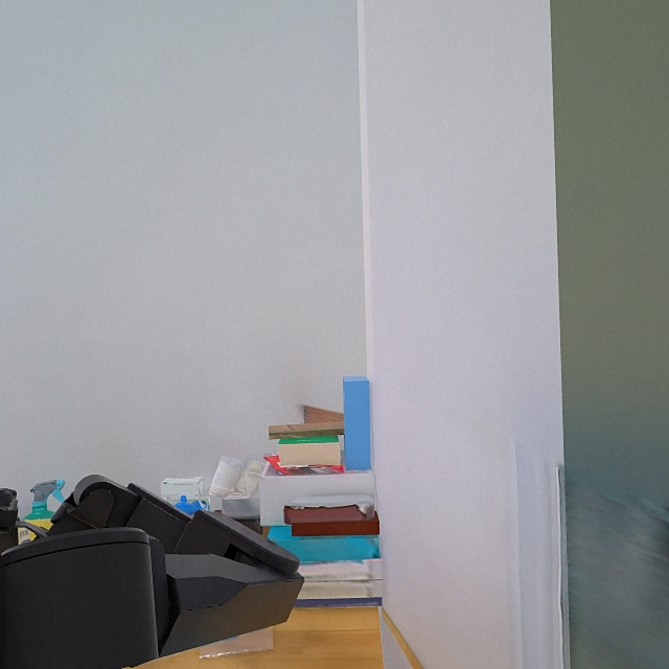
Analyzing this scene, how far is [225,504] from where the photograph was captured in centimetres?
121.1

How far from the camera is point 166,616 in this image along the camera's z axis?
51.5cm

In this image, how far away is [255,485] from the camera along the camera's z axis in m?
1.299

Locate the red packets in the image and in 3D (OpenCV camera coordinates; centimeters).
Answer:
(303, 467), at (-6.3, 27.2, 113.9)

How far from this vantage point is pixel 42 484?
4.137 ft

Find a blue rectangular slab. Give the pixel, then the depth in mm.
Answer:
[362,451], 1173 mm

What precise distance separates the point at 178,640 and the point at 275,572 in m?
0.235

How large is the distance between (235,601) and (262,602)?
0.083 meters

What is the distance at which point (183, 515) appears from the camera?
846mm

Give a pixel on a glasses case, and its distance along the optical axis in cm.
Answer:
(349, 511), 106.4 cm

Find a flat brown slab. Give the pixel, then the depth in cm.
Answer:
[312, 428], 126.2 cm

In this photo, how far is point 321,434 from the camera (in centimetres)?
122.7

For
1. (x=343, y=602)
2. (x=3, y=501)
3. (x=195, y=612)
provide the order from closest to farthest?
(x=195, y=612) → (x=343, y=602) → (x=3, y=501)

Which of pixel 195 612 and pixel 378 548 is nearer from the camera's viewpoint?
pixel 195 612

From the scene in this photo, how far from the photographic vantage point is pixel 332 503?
3.514 ft

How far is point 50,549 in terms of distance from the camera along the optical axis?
43.1cm

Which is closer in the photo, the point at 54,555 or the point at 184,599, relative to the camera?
the point at 54,555

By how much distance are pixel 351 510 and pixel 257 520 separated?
0.837 feet

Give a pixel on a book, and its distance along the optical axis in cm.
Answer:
(308, 586), 104.4 cm

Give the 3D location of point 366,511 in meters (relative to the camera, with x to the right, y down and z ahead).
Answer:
(0.061, 0.339, 1.068)

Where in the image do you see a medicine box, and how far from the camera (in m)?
(176,486), 1.295 m

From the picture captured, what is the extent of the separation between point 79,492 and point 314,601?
0.482 m

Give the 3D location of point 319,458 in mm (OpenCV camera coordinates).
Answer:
(-32, 258, 1162)
